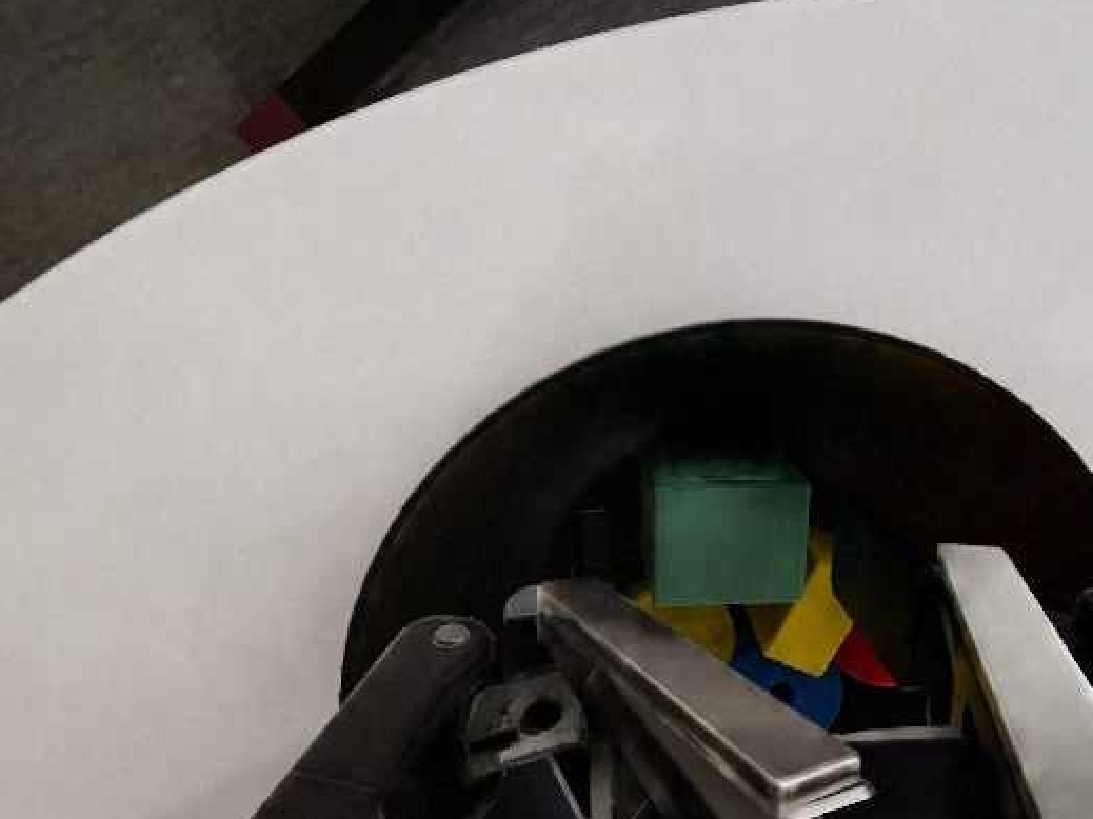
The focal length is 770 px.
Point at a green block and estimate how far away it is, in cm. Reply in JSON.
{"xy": [752, 531], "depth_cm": 18.1}
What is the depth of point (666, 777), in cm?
7.7
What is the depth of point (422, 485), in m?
0.146
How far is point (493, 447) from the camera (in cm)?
17.8
